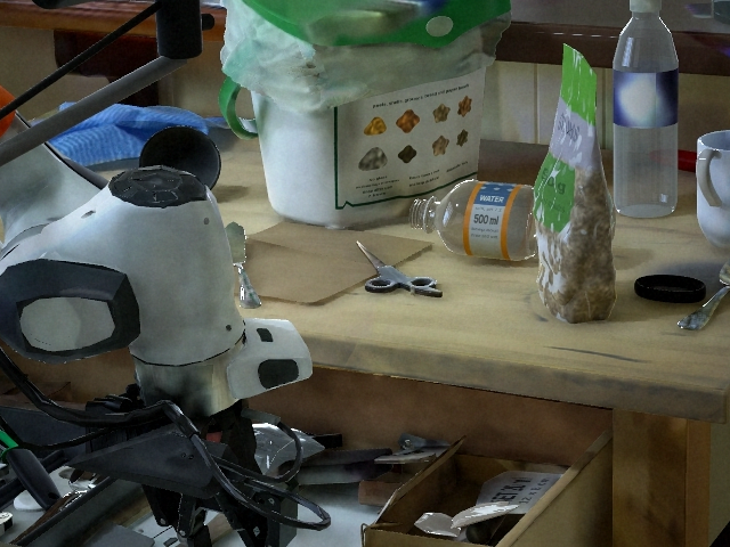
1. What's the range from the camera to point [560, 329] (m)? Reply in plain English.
The distance from the camera to point [560, 329] comes out to 1.62 meters.
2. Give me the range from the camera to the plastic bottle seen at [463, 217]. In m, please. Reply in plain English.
The plastic bottle seen at [463, 217] appears at a camera distance of 1.78 meters.
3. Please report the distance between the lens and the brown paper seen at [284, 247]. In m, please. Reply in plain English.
The brown paper seen at [284, 247] lies at roughly 1.86 meters from the camera.
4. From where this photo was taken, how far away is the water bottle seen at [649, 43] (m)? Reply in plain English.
The water bottle seen at [649, 43] is at a depth of 1.87 meters.
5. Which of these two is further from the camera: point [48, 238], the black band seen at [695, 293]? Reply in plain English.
Out of point [48, 238] and the black band seen at [695, 293], the one further from the camera is the black band seen at [695, 293].
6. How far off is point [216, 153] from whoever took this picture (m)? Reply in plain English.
Point [216, 153] lies at roughly 2.03 meters from the camera.
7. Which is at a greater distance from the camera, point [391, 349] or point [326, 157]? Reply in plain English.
When point [391, 349] and point [326, 157] are compared by camera distance, the farther is point [326, 157].
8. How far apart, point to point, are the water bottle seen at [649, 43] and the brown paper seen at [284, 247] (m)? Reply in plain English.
The direct distance between the water bottle seen at [649, 43] and the brown paper seen at [284, 247] works out to 0.39 meters.
